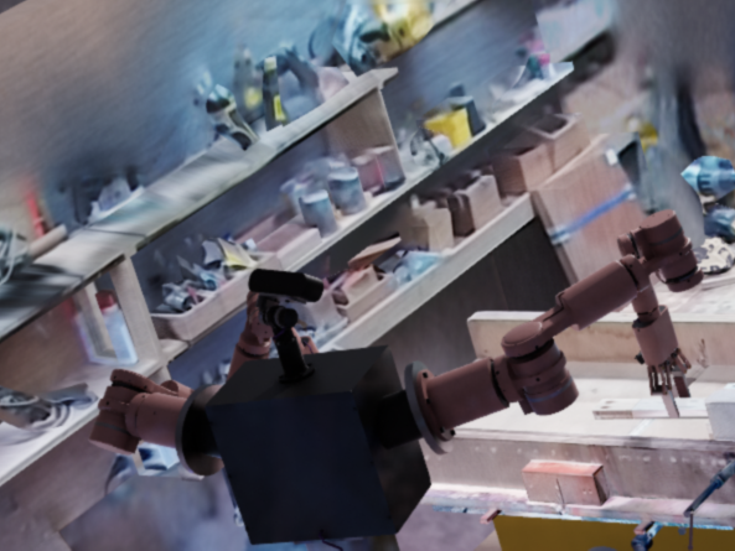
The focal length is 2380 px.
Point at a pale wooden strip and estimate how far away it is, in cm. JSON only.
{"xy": [658, 410], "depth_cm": 445.3}
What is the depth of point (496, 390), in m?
4.043
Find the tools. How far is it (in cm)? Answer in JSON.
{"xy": [311, 93], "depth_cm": 601.0}
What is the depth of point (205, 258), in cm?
574.2
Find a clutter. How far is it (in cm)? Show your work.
Location: (425, 140)
Opposite edges: (415, 135), (443, 163)
Size in pixels = √((443 - 415)² + (163 - 135)²) = 40 px
Real size ≈ 10.6 cm
Depth = focal length · real size / size in pixels = 2380 · 10.6 / 40 = 630.7 cm
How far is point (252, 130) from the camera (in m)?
5.839
